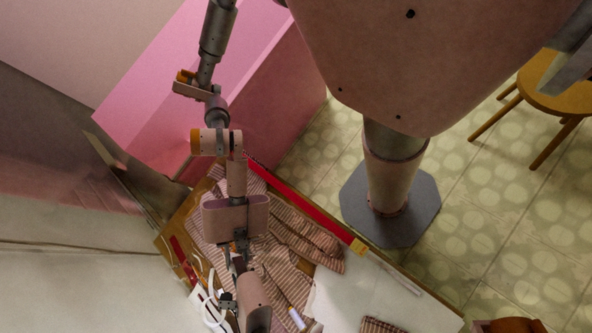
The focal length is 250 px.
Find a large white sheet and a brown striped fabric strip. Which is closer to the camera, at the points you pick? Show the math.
Large white sheet: pixel (355, 287), depth ≈ 63.1 cm
Brown striped fabric strip: pixel (284, 217), depth ≈ 74.8 cm
Depths: 63.1 < 74.8
Closer to the camera: large white sheet
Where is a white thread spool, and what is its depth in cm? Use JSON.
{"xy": [300, 327], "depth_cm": 62.3}
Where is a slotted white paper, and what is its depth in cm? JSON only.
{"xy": [197, 303], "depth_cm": 72.1}
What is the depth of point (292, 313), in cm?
63.9
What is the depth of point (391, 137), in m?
0.549
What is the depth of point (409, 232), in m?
1.304
